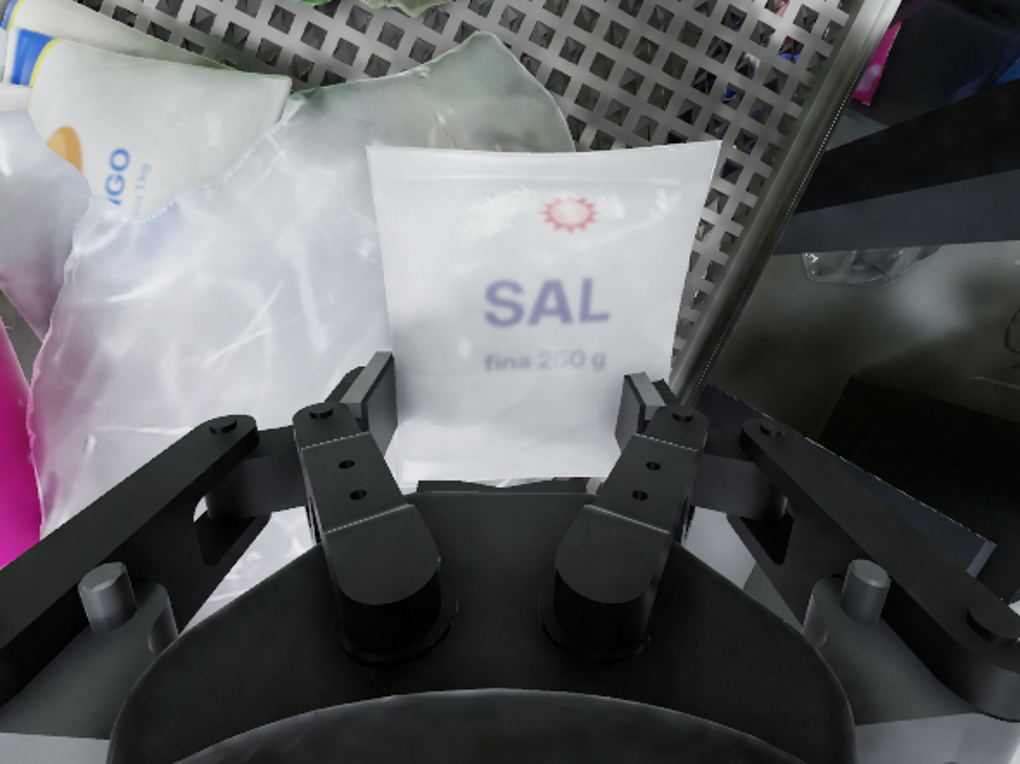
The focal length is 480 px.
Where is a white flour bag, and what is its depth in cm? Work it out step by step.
Pixel: (161, 118)
Edges: (122, 209), (150, 59)
Span in pixels = √((150 - 122)² + (209 - 59)²) = 153 px
Physical span ≈ 7.3 cm
Depth = focal length · physical span / span in pixels = 480 · 7.3 / 153 = 22.9 cm
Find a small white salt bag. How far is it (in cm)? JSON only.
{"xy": [590, 296], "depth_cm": 13.1}
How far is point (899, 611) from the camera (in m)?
0.07
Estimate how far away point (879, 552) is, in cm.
7.3
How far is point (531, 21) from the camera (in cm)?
31.6
